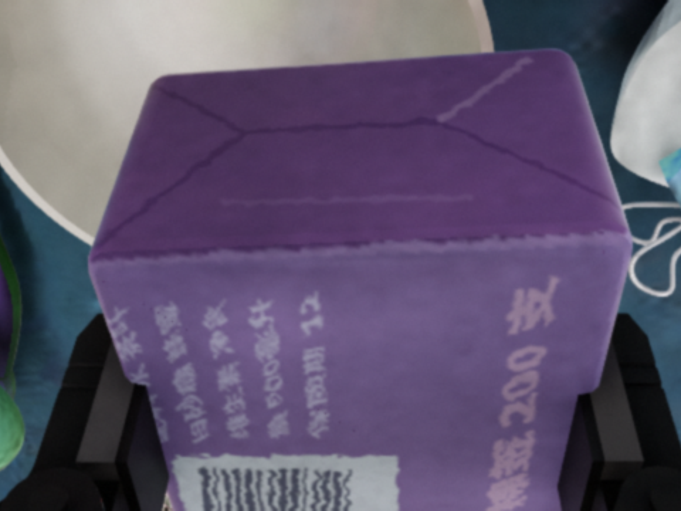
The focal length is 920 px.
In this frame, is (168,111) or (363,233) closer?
(363,233)

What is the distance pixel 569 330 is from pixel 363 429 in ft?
0.11

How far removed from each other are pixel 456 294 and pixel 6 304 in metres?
0.23

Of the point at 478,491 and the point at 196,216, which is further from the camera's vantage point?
the point at 478,491

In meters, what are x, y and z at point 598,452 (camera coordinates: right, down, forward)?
(0.033, 0.026, 0.119)

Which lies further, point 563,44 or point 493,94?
point 563,44

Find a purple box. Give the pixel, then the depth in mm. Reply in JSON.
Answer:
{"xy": [366, 372], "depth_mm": 126}

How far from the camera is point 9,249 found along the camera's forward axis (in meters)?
0.32

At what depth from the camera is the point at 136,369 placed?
128 millimetres

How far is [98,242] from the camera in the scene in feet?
0.39

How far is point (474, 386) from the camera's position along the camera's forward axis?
12.6 centimetres

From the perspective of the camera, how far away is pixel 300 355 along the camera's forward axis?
12.4cm

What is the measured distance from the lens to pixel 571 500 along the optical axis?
0.430 ft

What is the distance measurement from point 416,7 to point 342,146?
0.385 feet

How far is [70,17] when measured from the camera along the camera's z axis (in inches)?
9.32

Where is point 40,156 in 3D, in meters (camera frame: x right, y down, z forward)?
(-0.073, -0.024, 0.229)

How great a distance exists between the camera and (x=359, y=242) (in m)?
0.11
